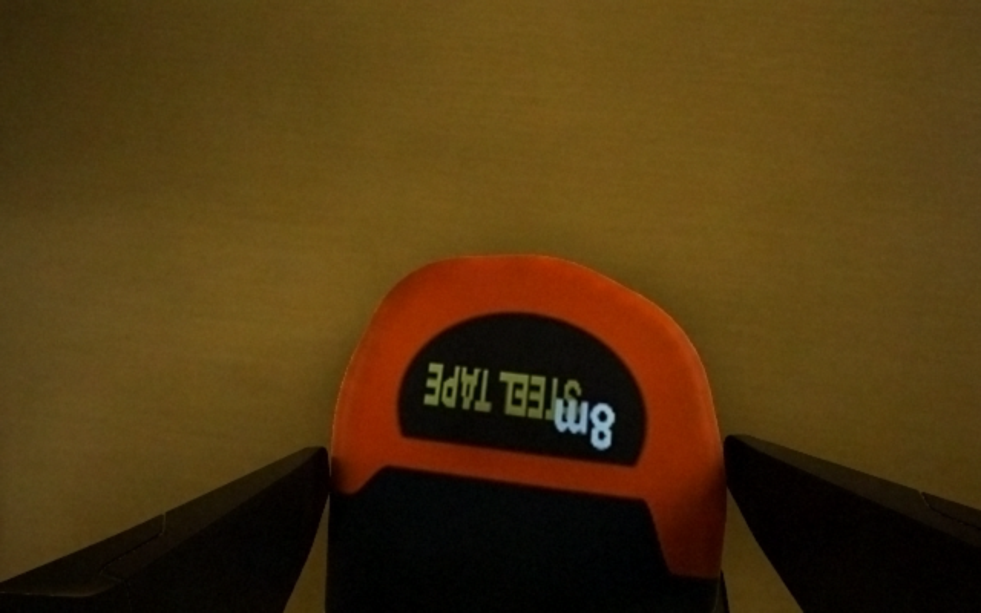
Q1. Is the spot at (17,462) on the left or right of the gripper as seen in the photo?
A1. Left.

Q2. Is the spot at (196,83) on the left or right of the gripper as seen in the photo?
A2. Left.

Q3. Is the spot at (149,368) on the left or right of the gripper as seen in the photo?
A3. Left.

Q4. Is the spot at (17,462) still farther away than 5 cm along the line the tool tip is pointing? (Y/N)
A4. N.

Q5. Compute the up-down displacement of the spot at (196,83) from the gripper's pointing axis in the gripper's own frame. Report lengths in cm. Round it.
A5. 10 cm up.

